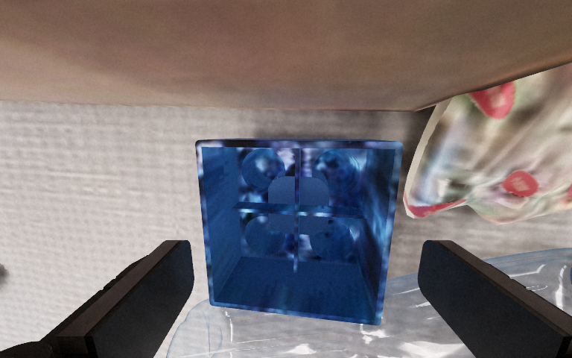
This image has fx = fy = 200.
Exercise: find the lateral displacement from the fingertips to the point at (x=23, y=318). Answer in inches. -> 9.4 to the left
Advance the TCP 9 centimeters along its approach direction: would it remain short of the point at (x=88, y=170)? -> no
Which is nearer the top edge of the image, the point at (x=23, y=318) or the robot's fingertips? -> the robot's fingertips
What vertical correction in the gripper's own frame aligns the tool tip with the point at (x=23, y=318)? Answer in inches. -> 4.4 down
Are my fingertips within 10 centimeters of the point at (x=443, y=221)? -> yes
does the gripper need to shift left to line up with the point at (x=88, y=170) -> yes
